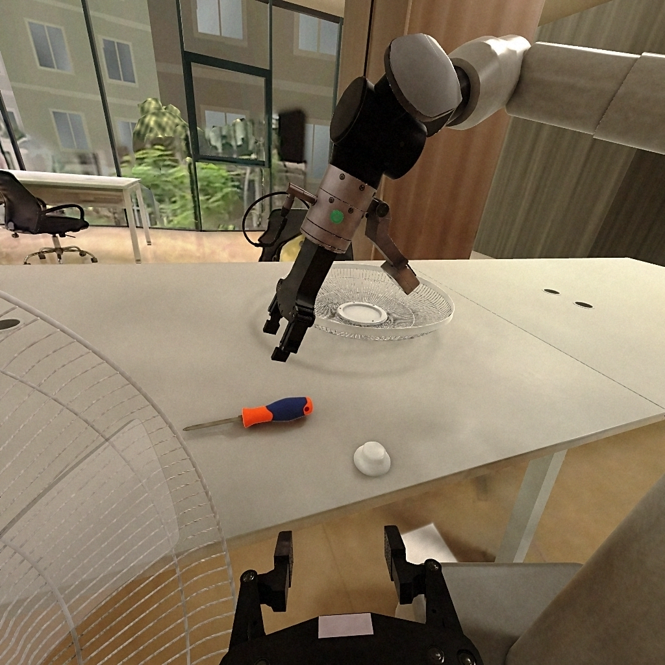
pixel (456,395) depth from viewpoint: 59 cm.
the white blade cap seen at (377,460) depth from viewpoint: 42 cm.
pixel (189,302) depth from viewpoint: 83 cm.
the white fan stand seen at (126,377) depth from viewpoint: 21 cm.
pixel (446,503) depth from viewpoint: 122 cm.
the clear fan blade seen at (108,530) depth from viewpoint: 16 cm.
pixel (528,296)/pixel (345,656) closer to camera: Pixel (345,656).
